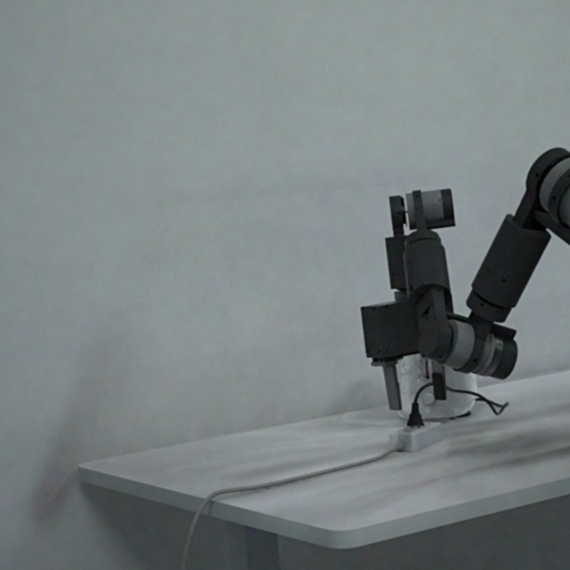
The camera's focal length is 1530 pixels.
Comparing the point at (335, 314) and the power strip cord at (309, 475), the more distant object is the point at (335, 314).
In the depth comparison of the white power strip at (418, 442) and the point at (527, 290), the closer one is the white power strip at (418, 442).
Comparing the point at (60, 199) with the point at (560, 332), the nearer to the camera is the point at (60, 199).
